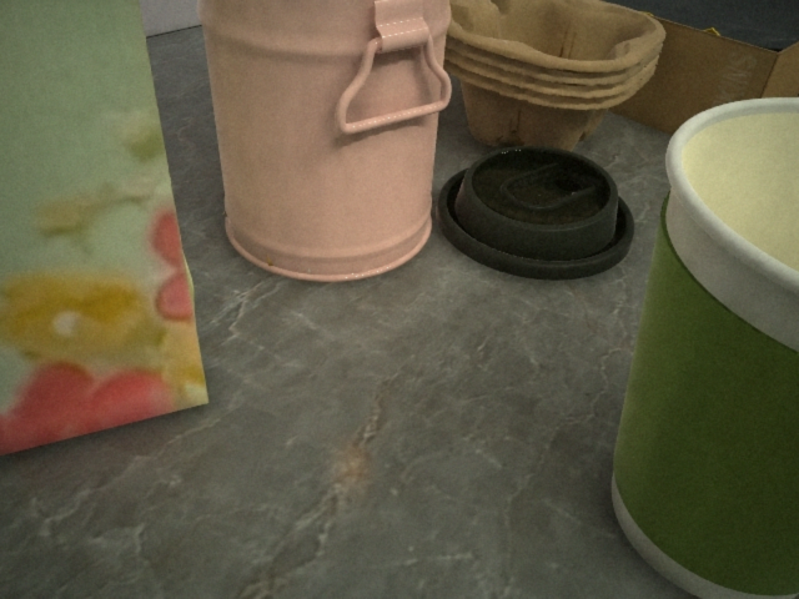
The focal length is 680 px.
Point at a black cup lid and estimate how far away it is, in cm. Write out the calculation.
Location: (508, 215)
Edges: (436, 213), (631, 213)
Span in the image = 631 − 436 = 195 px
Actual span ≈ 9.1 cm
Distance = focal length × actual span ÷ span in the image = 680 × 9.1 ÷ 195 = 31.7 cm
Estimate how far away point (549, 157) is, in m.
0.33
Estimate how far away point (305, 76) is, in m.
0.22
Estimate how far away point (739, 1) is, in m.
0.44
